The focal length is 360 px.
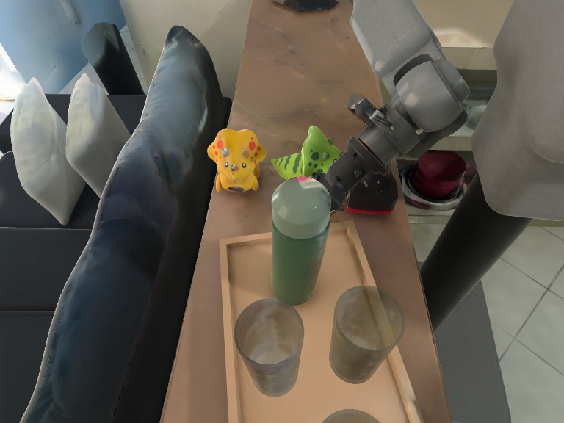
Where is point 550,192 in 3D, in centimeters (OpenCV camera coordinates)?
(40.3, -2.9, 54.4)

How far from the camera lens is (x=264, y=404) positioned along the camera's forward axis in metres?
0.45

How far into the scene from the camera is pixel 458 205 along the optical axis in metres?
0.77

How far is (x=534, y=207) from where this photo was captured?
57.4 centimetres

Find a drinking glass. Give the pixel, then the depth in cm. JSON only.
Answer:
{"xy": [263, 327], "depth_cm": 42.4}

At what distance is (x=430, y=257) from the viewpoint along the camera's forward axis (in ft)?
2.97

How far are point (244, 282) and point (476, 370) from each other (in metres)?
0.99

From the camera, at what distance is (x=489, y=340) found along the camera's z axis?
122.0 centimetres

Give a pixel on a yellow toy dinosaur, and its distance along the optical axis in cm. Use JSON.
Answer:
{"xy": [238, 169], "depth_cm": 63.8}

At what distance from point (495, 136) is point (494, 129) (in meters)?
0.01

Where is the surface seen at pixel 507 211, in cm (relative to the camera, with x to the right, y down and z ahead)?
(36.9, -0.1, 59.2)

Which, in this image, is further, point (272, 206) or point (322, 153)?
point (322, 153)

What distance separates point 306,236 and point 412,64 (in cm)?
33.7

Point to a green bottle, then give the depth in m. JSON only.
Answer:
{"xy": [294, 275], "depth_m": 0.451}

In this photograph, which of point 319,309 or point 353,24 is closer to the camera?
point 319,309

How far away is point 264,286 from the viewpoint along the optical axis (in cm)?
54.9

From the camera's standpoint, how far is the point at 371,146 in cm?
51.9

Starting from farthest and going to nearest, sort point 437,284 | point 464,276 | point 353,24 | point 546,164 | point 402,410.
point 437,284, point 464,276, point 353,24, point 546,164, point 402,410

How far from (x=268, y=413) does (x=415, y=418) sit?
0.17m

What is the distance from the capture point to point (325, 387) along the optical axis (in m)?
0.46
